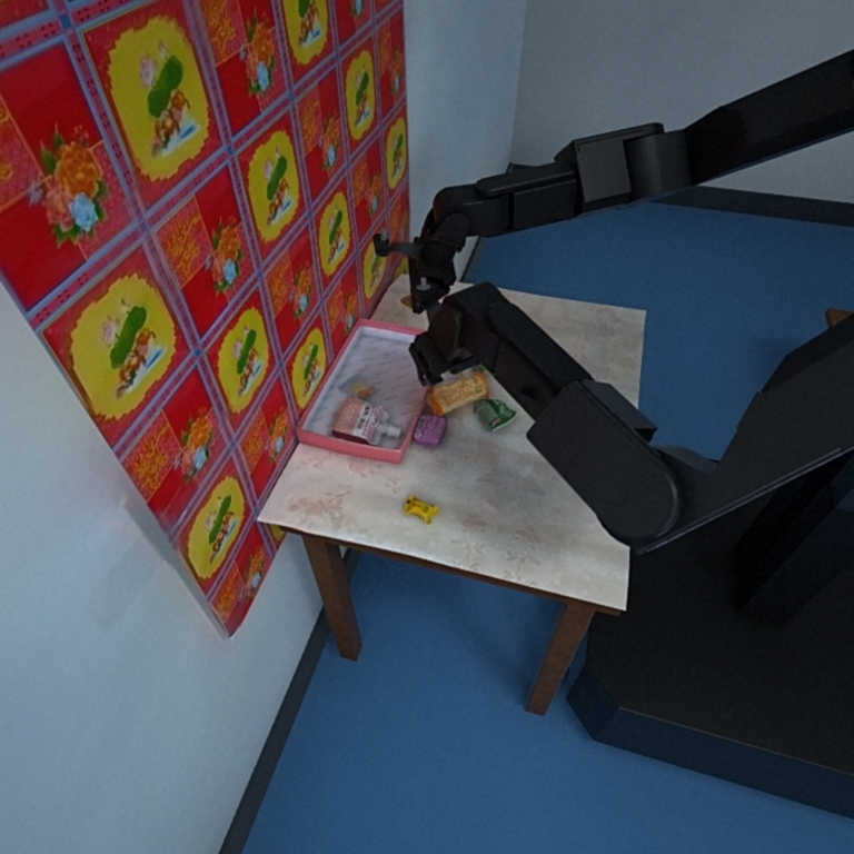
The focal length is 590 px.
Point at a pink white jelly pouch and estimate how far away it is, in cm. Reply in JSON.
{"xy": [365, 418], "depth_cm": 92.6}
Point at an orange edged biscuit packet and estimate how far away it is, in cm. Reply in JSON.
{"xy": [467, 389], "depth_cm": 97.9}
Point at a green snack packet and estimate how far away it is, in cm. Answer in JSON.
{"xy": [490, 410], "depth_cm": 94.5}
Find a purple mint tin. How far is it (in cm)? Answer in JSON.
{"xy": [434, 434], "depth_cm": 92.8}
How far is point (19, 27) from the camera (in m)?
0.37
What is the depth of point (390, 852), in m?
1.06
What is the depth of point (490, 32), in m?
1.72
